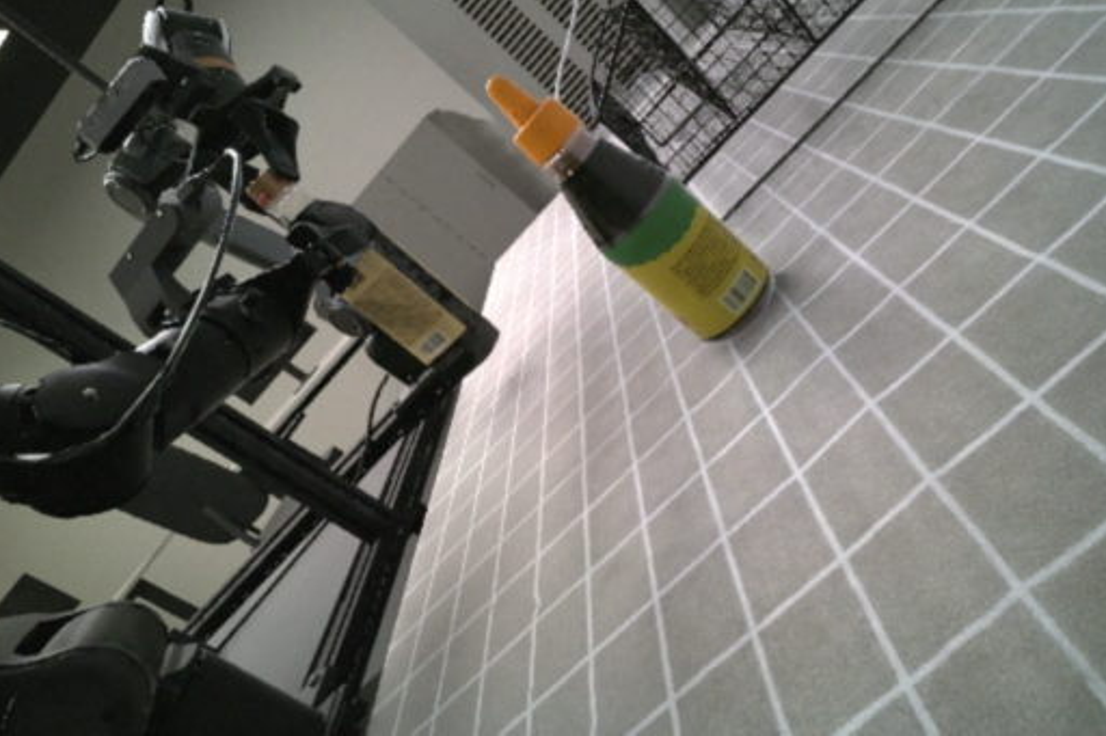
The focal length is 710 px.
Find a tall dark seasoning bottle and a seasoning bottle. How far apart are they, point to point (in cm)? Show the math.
Tall dark seasoning bottle: pixel (415, 303), depth ≈ 62.1 cm
Seasoning bottle: pixel (705, 270), depth ≈ 36.0 cm
Offset across the image ≈ 23.0 cm
Depth offset = 62.1 - 36.0 = 26.1 cm
Distance = sqrt(offset across the image^2 + depth offset^2) = sqrt(23.0^2 + 26.1^2) = 34.8 cm
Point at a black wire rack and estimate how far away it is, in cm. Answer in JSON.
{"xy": [601, 106], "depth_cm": 47.7}
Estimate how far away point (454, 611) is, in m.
0.429
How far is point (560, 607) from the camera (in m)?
0.340
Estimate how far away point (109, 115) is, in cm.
57.2
